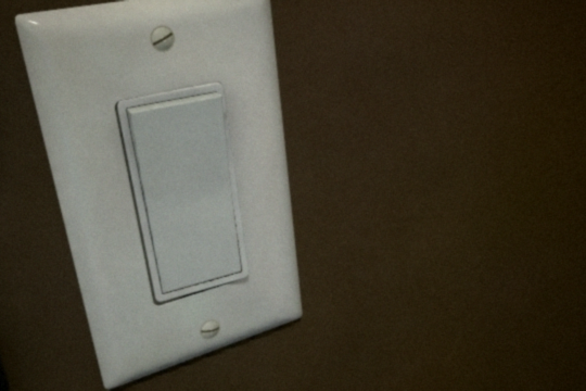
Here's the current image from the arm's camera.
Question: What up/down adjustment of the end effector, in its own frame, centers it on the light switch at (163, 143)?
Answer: 0.9 centimeters up

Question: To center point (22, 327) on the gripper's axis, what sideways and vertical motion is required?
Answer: 8.2 centimeters left, 4.4 centimeters down

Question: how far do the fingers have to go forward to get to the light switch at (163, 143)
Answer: 9.2 centimeters

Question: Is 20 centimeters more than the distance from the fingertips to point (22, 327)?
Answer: yes

